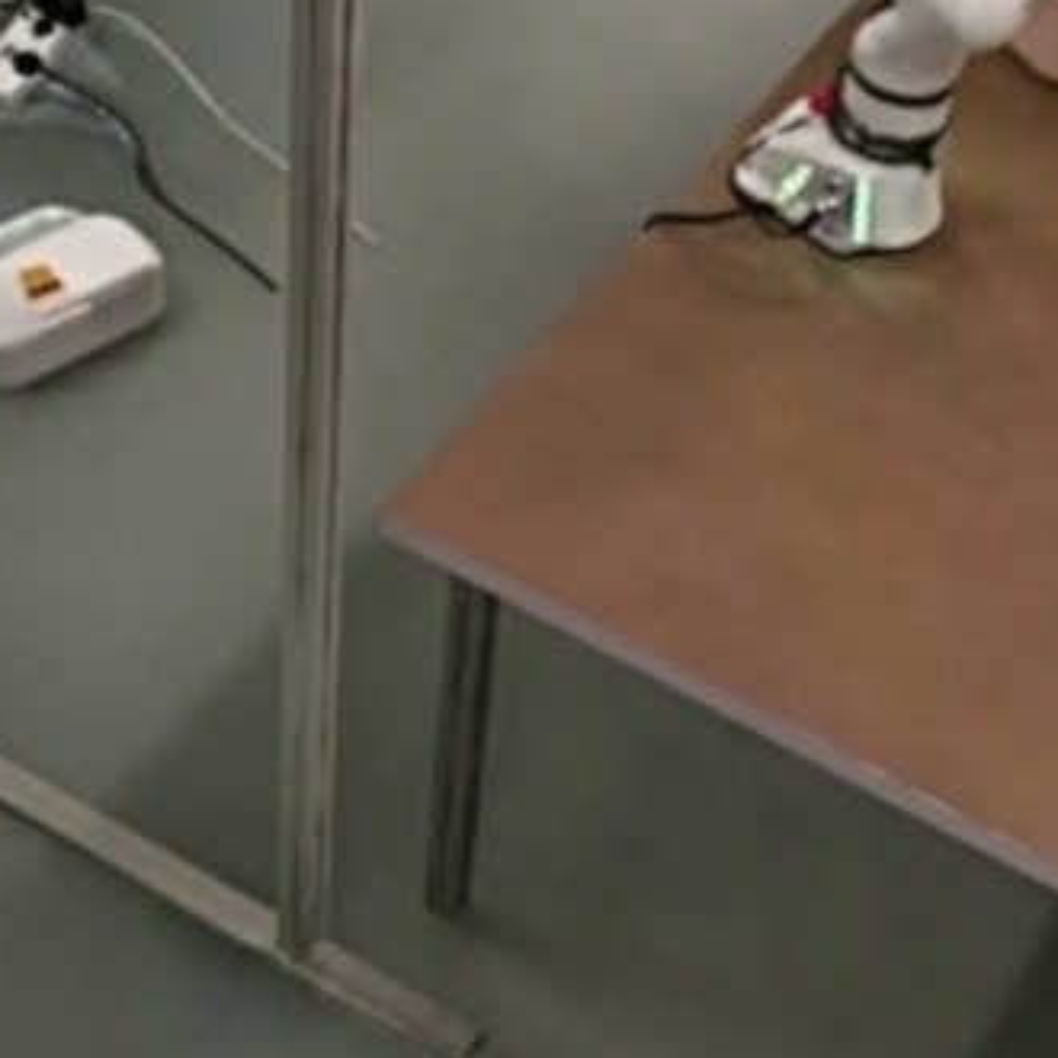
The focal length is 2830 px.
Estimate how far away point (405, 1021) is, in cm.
306.4
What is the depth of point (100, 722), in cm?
329.3
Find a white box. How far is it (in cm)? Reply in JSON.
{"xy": [30, 322], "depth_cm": 358.9}
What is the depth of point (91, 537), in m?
3.48
